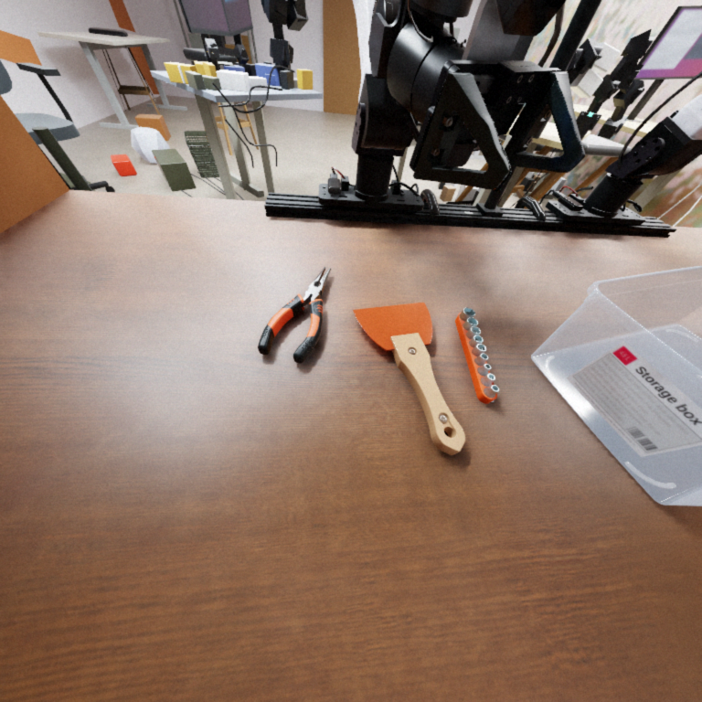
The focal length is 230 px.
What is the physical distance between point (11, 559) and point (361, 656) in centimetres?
22.6

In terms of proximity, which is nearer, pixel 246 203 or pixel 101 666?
pixel 101 666

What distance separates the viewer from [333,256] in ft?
1.235

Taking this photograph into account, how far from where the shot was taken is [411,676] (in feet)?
0.433

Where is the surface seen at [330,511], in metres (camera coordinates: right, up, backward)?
(-0.016, -0.121, -0.175)

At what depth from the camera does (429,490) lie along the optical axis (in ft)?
0.618

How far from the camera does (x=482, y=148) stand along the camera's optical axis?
17.7cm

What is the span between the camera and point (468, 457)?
20.6cm

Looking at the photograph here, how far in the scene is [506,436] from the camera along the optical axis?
221 millimetres

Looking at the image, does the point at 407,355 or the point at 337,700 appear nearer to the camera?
the point at 337,700

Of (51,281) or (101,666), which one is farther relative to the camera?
(51,281)

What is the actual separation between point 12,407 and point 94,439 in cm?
8.5

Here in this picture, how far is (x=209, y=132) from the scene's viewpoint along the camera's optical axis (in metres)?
1.416

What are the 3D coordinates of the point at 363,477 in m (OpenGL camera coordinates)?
(0.010, -0.104, -0.190)

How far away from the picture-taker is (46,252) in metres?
0.322

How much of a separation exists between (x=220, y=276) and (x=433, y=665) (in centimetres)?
41.5

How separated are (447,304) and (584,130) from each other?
170.1 cm

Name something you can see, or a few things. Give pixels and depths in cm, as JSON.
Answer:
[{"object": "orange scraper", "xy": [406, 333], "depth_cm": 27.1}]
